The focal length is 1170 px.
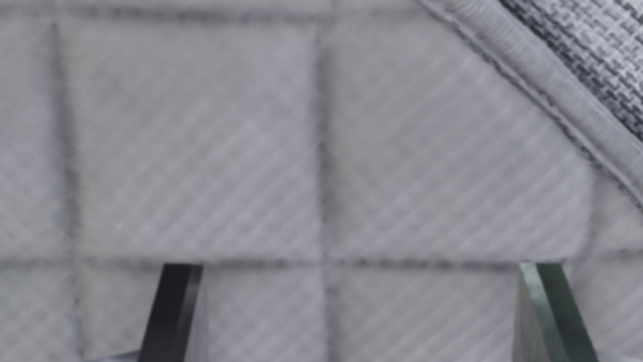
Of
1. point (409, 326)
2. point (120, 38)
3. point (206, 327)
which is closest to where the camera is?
point (206, 327)

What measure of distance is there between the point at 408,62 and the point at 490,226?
3.9 centimetres

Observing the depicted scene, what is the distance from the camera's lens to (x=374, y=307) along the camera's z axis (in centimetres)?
24.8

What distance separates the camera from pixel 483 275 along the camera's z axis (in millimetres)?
246

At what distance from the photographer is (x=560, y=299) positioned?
0.192 m

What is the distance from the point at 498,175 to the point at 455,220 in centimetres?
1.3

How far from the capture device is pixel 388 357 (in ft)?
0.830

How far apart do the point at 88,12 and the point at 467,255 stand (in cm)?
9.1

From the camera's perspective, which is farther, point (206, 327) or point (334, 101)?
point (334, 101)

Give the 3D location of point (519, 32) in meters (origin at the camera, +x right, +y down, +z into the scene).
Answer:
(0.038, -0.029, 0.227)

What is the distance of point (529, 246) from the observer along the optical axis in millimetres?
244

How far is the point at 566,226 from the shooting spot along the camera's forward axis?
243 mm

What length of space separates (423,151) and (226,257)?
47 millimetres

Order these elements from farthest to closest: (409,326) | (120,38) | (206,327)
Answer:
(409,326)
(120,38)
(206,327)

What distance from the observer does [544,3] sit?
23.8 cm

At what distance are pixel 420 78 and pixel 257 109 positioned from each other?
0.107 ft

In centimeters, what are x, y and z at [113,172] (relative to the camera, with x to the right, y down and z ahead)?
(-4.2, -0.2, 23.7)

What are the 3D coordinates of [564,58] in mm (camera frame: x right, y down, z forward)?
(50, -25, 243)

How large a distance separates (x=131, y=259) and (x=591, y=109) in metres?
0.099

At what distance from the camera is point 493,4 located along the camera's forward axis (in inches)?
8.87

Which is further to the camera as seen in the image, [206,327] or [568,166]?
[568,166]

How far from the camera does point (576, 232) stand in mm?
244

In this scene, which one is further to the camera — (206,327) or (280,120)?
(280,120)
